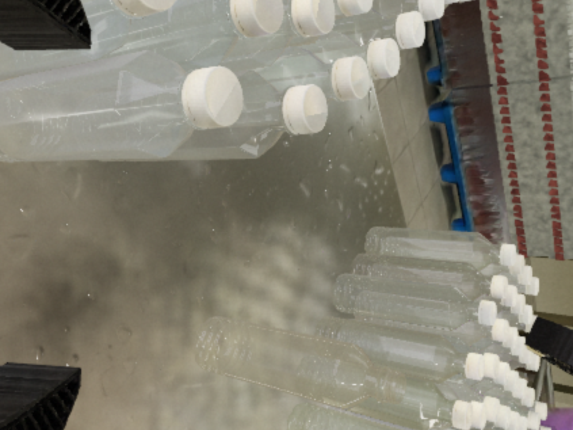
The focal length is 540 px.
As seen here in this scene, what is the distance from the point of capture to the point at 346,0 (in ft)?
1.222

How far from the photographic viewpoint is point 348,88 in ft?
1.214

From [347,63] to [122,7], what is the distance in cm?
18.2

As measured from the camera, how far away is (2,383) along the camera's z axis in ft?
0.513

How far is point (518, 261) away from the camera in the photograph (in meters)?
0.803

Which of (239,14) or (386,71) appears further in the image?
(386,71)

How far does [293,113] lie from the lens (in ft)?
1.064

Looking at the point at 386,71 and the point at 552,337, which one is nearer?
the point at 386,71

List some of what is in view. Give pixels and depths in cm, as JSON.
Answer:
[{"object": "bottle", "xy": [77, 105], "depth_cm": 28.6}]

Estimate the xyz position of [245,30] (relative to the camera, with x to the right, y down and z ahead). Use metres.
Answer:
(-0.022, -0.100, 0.290)

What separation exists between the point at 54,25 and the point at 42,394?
102 millimetres

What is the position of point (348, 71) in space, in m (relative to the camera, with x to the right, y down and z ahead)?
(0.042, -0.098, 0.366)

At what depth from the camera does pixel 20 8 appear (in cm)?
13.7

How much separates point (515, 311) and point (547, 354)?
1.307 feet

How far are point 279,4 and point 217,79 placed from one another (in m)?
0.070

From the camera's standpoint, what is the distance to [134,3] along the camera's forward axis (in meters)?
0.222

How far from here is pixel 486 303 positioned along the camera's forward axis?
0.684m
